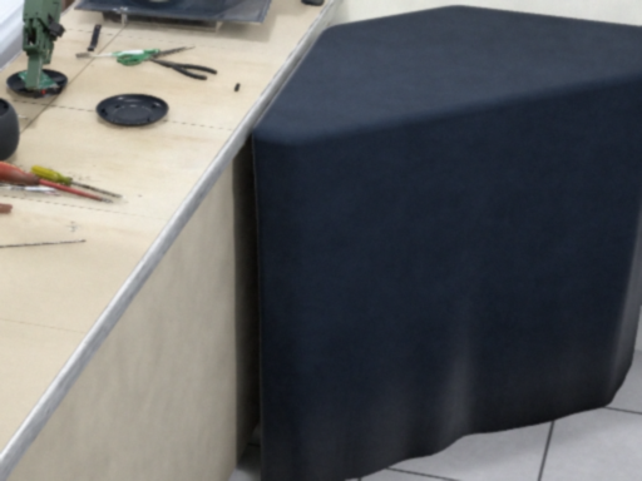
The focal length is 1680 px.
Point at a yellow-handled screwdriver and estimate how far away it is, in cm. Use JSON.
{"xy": [69, 181], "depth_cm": 316.2}
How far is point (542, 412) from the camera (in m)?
4.12
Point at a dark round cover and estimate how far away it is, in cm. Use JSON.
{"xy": [138, 112], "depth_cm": 346.6}
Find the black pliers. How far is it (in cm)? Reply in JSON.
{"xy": [178, 69], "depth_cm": 365.8}
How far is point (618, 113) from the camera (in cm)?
376.6
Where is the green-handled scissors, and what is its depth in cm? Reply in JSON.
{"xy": [139, 56], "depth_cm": 371.2}
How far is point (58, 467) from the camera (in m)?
2.75
